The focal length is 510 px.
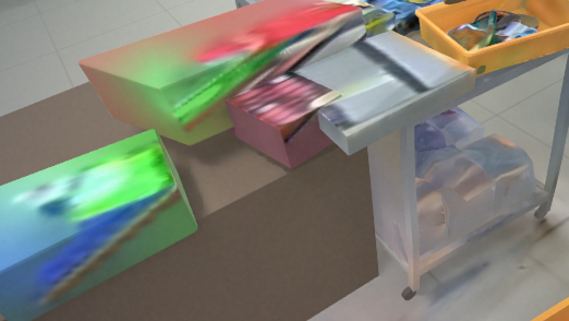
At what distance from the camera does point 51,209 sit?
110.3cm

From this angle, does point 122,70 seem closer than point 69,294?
No

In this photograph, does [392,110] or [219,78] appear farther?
[219,78]

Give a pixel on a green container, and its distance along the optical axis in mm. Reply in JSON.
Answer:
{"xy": [49, 227], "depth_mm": 1062}

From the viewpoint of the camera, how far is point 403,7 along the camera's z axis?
146.6 centimetres

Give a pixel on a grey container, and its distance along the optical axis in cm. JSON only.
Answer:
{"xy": [375, 81], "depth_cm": 120.8}

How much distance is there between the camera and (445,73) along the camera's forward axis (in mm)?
1184

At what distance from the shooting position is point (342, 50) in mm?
1339

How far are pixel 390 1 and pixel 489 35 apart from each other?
0.35 metres

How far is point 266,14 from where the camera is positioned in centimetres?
133.2

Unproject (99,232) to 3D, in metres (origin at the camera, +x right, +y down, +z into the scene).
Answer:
(-0.377, 0.146, 1.065)

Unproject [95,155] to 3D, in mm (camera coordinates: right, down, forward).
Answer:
(-442, -12, 1219)

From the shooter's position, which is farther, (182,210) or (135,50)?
(135,50)

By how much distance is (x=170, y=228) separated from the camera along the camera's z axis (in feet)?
3.79

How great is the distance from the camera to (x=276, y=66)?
49.79 inches

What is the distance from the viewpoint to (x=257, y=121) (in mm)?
1178

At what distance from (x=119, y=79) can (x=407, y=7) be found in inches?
32.37

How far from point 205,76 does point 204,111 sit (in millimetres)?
90

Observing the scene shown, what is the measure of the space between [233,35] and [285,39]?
13.2 centimetres
